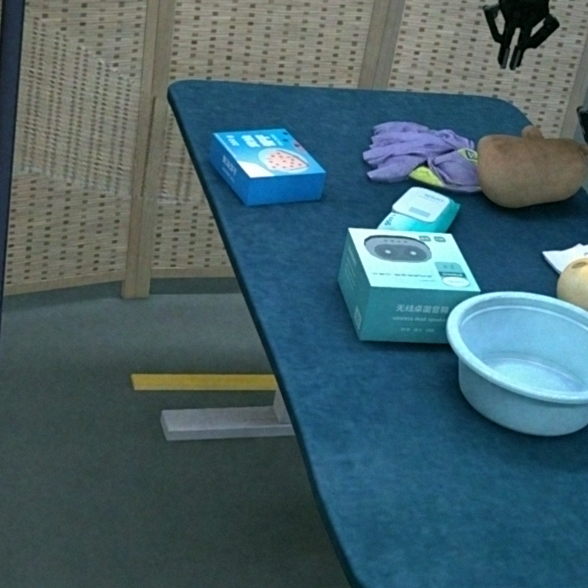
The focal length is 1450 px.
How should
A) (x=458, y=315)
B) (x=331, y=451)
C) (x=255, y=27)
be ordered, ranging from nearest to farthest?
(x=331, y=451) < (x=458, y=315) < (x=255, y=27)

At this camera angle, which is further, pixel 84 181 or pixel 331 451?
pixel 84 181

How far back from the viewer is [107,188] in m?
3.23

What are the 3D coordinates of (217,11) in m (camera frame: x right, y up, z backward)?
(-0.163, 0.602, -3.093)

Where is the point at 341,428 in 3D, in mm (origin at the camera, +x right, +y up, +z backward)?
(62, -175, -1887)

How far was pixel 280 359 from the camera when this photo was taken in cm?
200.0

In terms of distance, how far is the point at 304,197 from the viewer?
7.902 ft

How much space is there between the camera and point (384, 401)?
1.96 metres

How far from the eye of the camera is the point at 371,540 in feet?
5.61

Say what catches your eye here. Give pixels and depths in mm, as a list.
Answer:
- light blue basin (534, 367): 2082 mm
- purple cloth (406, 143): 2576 mm
- blue box (264, 153): 2422 mm
- green box (382, 304): 2047 mm
- brown plush toy (520, 173): 2435 mm

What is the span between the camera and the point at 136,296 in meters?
3.44

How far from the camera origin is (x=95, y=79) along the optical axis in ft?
10.06

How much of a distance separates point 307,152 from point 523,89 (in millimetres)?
957

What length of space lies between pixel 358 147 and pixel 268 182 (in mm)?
322

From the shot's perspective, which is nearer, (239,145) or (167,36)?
(239,145)

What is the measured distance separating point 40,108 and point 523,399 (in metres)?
1.51

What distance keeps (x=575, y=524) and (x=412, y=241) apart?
1.779ft

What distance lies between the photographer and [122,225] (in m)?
3.31
